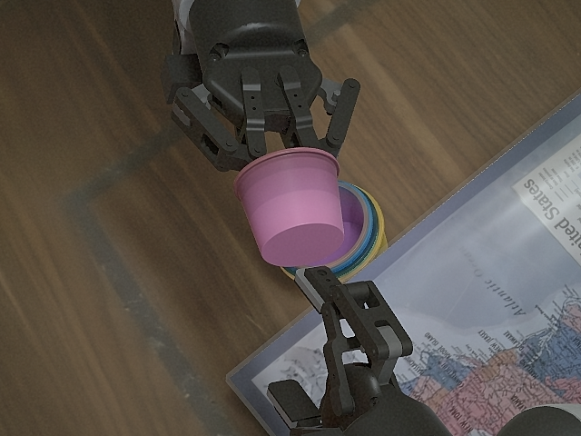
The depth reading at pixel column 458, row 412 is 5.3 feet.
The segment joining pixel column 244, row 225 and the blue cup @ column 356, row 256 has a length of 0.5 feet.
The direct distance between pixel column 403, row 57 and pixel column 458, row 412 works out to 1.0 feet.
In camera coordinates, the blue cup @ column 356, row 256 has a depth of 5.4 feet.
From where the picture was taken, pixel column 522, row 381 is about 5.3 feet away.
